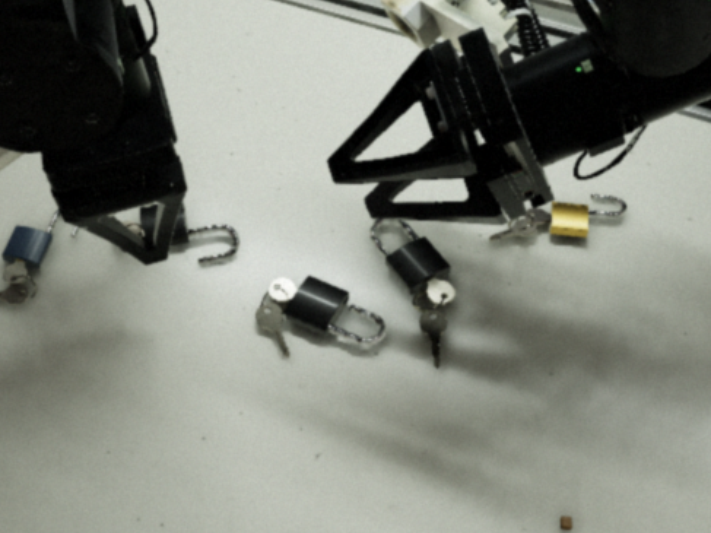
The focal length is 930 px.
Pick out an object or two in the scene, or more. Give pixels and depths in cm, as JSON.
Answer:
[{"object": "keys", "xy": [273, 320], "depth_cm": 57.6}, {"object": "blue padlock", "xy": [22, 248], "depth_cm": 60.7}, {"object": "black padlock", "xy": [314, 311], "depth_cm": 57.0}, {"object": "gold padlock", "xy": [574, 219], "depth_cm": 60.3}]

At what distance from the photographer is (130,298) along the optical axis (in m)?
0.60

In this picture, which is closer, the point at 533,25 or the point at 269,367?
the point at 533,25

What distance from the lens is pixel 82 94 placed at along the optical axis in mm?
375

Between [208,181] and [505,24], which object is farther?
[208,181]

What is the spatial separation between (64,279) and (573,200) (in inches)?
13.43

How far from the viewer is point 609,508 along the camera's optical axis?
1.661 feet

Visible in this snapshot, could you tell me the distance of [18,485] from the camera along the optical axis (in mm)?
529

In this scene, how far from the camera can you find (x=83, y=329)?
0.58 m

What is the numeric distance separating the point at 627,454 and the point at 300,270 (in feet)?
0.76

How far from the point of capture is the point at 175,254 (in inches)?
24.19

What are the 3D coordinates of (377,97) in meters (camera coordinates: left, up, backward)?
(-0.016, 0.125, -0.688)

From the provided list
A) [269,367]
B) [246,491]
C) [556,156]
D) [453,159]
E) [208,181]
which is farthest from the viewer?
[208,181]

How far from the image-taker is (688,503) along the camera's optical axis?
0.51 meters

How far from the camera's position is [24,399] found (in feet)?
1.84

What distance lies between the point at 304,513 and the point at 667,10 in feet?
1.04

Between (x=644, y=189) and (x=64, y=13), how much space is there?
1.372ft

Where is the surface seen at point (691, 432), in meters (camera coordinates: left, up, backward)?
(-0.194, -0.096, -0.529)
